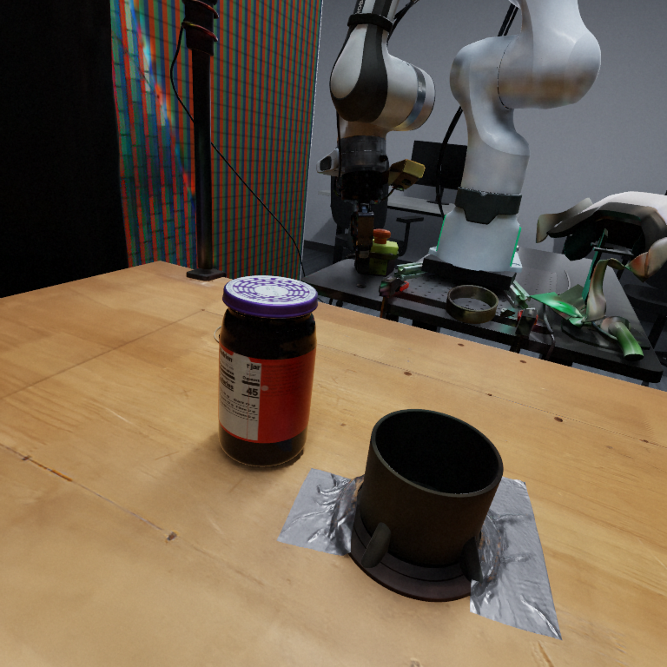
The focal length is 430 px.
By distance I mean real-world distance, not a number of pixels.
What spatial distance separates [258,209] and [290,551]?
1.34m

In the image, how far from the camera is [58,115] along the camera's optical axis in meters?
0.71

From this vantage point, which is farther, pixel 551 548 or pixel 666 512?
pixel 666 512

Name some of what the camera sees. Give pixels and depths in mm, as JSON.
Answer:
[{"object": "short silver tape", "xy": [313, 505], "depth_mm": 295}, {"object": "white curved shell", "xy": [637, 225], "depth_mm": 683}, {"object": "black jar holder", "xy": [426, 454], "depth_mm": 311}]

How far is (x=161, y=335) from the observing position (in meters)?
0.51

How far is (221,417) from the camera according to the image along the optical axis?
32.0 centimetres

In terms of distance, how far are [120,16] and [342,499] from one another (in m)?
1.03

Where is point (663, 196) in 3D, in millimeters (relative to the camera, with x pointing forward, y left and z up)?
(671, -516, 214)

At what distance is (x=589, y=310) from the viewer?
670 mm

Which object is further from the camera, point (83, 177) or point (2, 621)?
point (83, 177)

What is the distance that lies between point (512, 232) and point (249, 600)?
0.76m

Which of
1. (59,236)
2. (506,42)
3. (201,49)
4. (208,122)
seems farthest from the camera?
(59,236)

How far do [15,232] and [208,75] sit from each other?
385 mm

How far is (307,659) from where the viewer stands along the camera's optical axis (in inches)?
8.17

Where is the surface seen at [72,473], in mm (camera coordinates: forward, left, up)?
(299, 182, -98)

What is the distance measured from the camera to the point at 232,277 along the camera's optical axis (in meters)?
1.43

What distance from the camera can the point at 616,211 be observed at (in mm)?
673

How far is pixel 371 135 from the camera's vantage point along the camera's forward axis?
28.55 inches
